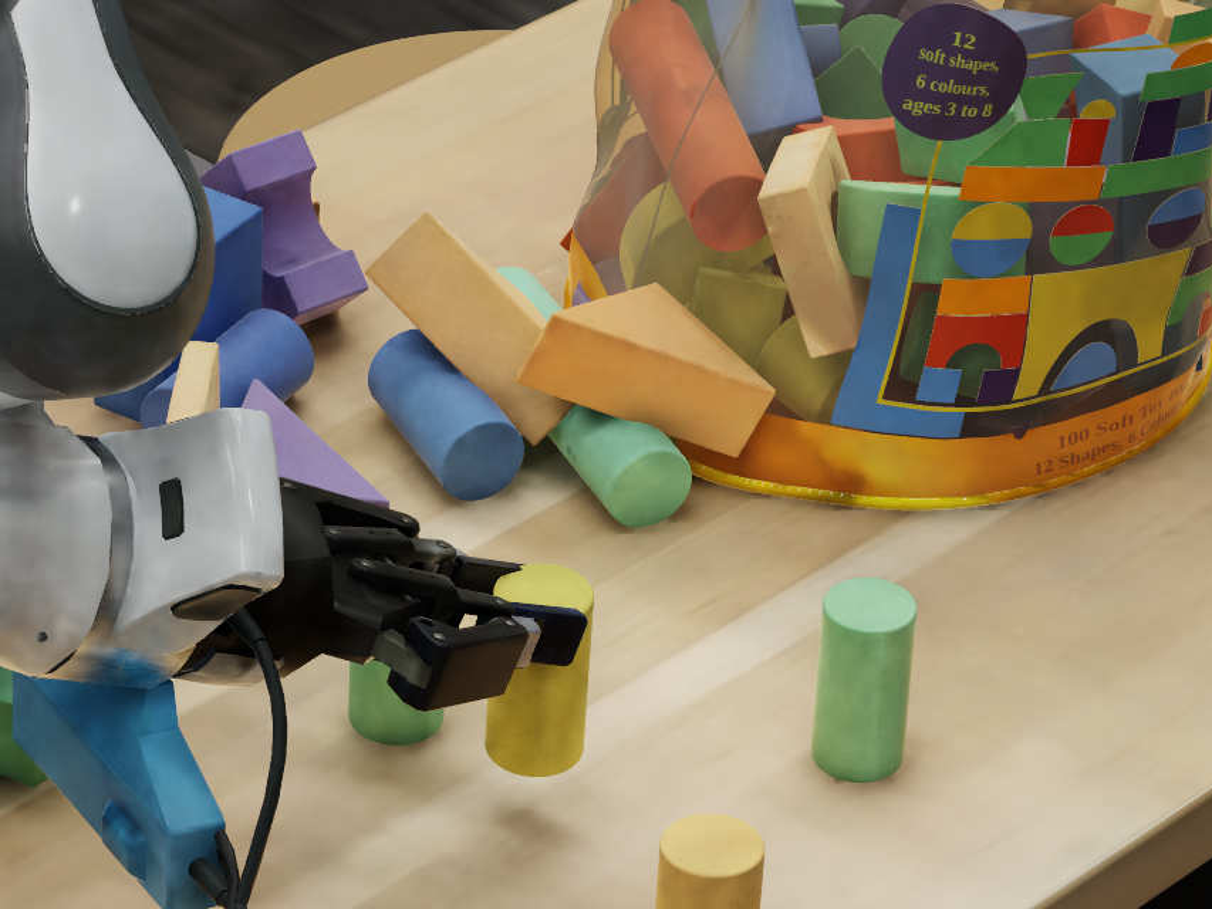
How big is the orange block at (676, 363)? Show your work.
Actual size ≈ 10.2 cm
Endpoints: (548, 320), (772, 396)
Apparent size = √((772 - 548)² + (396 - 320)²) = 237 px
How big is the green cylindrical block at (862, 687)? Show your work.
Actual size ≈ 8.1 cm
Endpoints: (854, 782), (872, 578)
Apparent size = √((872 - 854)² + (782 - 578)²) = 205 px
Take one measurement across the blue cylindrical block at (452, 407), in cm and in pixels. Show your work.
Actual size ≈ 3.8 cm
Endpoints: (409, 443), (479, 387)
Apparent size = √((479 - 409)² + (443 - 387)²) = 90 px
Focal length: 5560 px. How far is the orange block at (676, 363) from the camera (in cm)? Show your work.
Depth = focal length × actual size / apparent size = 5560 × 10.2 / 237 = 239.3 cm
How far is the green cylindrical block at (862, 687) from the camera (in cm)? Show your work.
Depth = focal length × actual size / apparent size = 5560 × 8.1 / 205 = 219.7 cm
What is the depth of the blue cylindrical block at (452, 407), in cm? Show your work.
Depth = focal length × actual size / apparent size = 5560 × 3.8 / 90 = 234.8 cm
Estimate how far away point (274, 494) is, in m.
1.914
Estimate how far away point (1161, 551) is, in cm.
231.5
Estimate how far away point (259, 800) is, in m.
2.140
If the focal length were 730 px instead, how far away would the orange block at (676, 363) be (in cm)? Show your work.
Depth = focal length × actual size / apparent size = 730 × 10.2 / 237 = 31.4 cm
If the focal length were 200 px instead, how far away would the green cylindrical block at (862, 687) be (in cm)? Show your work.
Depth = focal length × actual size / apparent size = 200 × 8.1 / 205 = 7.9 cm
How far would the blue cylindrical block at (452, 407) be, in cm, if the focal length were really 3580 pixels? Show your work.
Depth = focal length × actual size / apparent size = 3580 × 3.8 / 90 = 151.2 cm
